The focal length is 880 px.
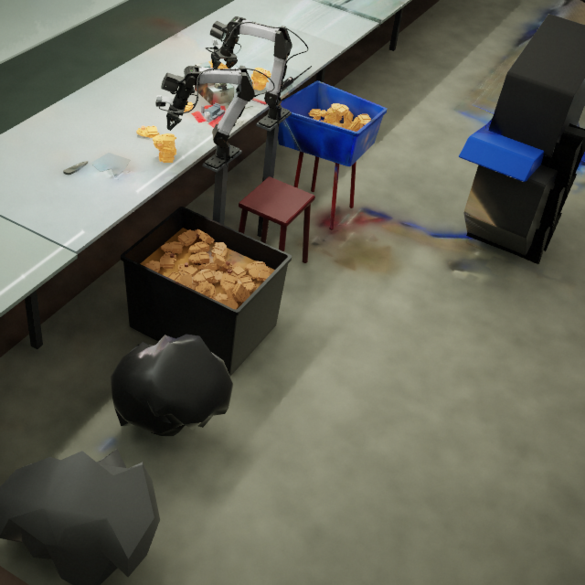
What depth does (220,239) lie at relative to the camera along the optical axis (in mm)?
4244

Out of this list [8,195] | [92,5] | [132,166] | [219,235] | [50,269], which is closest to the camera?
[50,269]

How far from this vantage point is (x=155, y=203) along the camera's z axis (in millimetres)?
5003

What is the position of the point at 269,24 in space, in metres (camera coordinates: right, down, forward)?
(-0.138, -1.587, 5.197)

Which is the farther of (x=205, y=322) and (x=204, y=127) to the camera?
(x=204, y=127)

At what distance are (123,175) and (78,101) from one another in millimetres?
681

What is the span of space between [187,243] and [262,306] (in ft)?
1.618

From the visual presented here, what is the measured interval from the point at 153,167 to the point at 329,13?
2028mm

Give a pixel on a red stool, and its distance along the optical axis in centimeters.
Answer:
[292,202], 439.3 centimeters

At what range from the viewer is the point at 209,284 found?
393.8 centimetres

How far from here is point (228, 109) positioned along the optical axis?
12.811ft

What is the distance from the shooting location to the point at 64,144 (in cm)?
403.1

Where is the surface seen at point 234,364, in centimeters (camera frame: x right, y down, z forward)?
(-26.7, 33.0, 404.3)

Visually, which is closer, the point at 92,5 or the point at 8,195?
the point at 8,195

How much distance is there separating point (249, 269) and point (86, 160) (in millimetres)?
882

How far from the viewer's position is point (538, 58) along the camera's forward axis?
4480 mm

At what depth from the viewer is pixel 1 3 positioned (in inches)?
198.33

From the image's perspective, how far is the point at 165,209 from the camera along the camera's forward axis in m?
4.968

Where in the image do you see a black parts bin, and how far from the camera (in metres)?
[244,282], 3.994 metres
